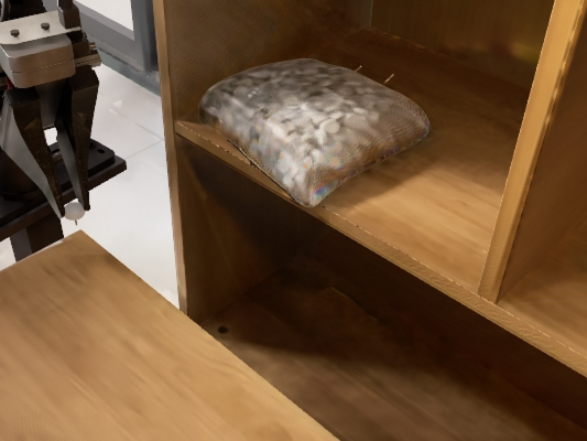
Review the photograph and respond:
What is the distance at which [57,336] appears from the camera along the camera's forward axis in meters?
0.547

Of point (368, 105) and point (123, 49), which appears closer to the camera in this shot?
point (368, 105)

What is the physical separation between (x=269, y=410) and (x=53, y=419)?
14.4 cm

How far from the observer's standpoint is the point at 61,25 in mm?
488

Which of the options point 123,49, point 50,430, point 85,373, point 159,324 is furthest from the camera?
point 123,49

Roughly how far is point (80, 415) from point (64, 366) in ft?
0.152

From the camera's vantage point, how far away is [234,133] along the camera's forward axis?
0.772 m

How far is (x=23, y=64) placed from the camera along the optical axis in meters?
0.466

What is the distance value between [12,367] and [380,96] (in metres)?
0.443

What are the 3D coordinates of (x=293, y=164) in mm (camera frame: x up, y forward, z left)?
(53, 709, 0)

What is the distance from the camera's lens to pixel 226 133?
78.5 centimetres

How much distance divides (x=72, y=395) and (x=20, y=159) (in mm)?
197

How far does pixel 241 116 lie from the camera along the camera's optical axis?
764mm

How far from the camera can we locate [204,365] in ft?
1.737

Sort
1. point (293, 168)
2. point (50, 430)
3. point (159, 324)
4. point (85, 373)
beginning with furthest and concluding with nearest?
point (293, 168), point (159, 324), point (85, 373), point (50, 430)

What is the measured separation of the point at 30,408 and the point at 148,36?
4.282 ft

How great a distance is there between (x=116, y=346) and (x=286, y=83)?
1.201ft

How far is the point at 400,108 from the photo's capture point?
0.768m

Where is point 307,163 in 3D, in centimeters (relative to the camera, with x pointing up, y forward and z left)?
(5.3, 70.1, -1.3)

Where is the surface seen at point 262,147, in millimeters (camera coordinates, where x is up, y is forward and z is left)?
(73, 737, 31)

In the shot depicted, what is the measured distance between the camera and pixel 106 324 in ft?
1.830

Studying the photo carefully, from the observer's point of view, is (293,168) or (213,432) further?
(293,168)

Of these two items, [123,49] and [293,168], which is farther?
[123,49]
